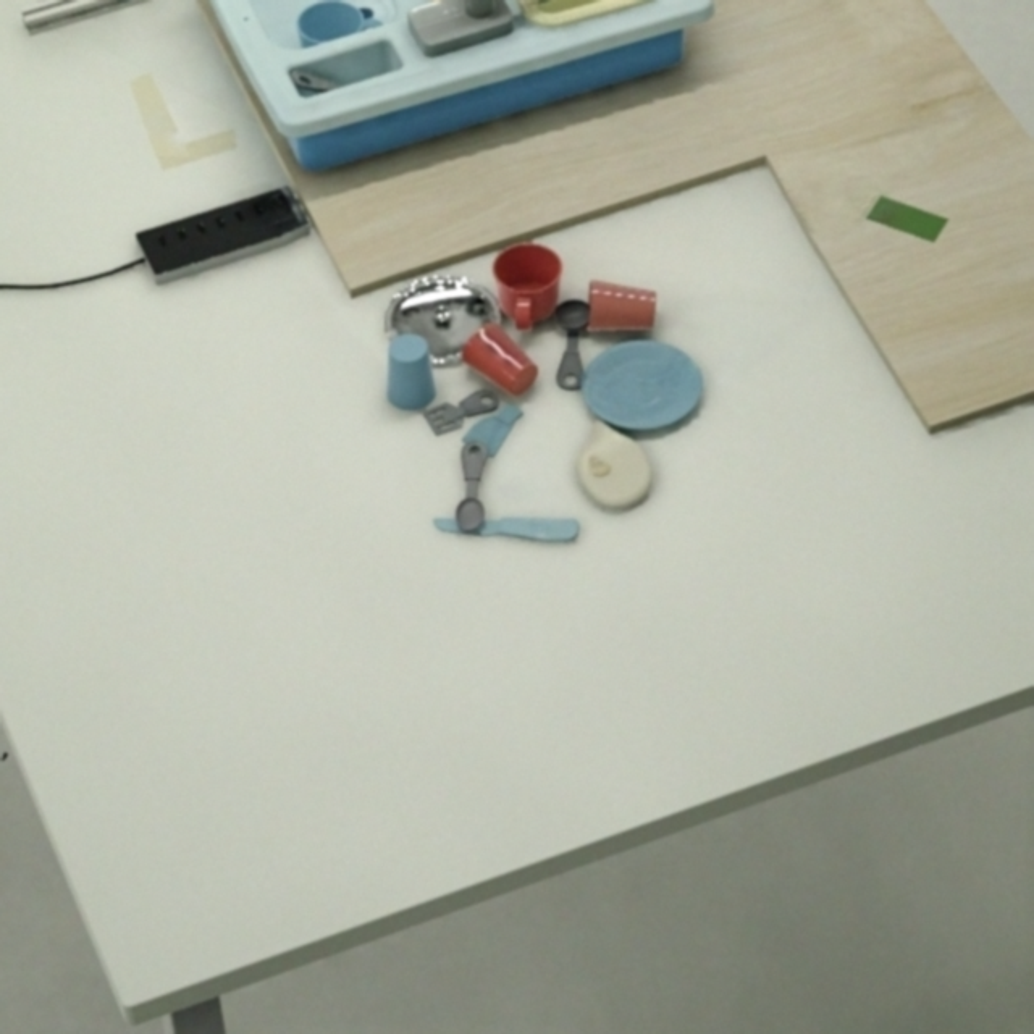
the usb hub at (199,254) span: 0.14 m.
true width of the red tumbler at (487,340): 0.04 m.
the red tumbler at (487,340) real-world length: 0.06 m.
the usb hub at (199,254) distance to camera: 3.46 m.
the red cup at (530,296) grasp width: 0.05 m.
